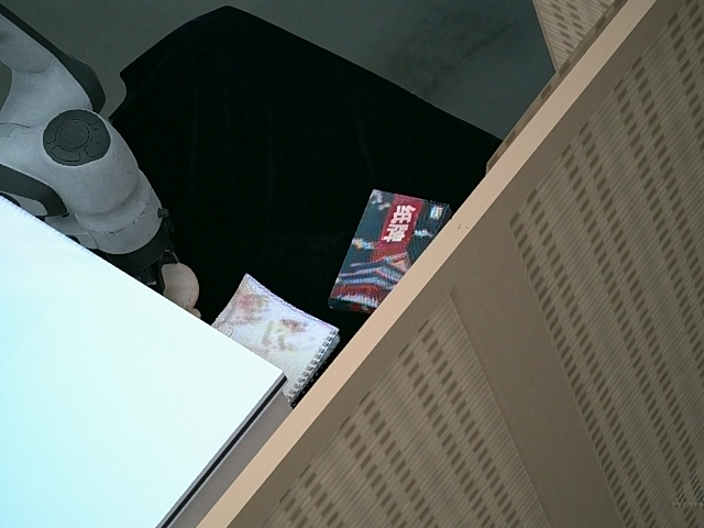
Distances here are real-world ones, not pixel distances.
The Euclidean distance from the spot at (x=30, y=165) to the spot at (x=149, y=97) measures 0.46 meters.
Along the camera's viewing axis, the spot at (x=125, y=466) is 2.55 meters out.
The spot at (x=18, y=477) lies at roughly 2.57 meters from the camera.
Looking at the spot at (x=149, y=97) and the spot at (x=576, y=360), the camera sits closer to the spot at (x=576, y=360).
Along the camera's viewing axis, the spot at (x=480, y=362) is 2.26 meters out.
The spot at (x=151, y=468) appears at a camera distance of 2.54 meters.
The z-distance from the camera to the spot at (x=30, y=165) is 3.05 meters.
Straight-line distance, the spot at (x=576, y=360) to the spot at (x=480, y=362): 0.22 meters.
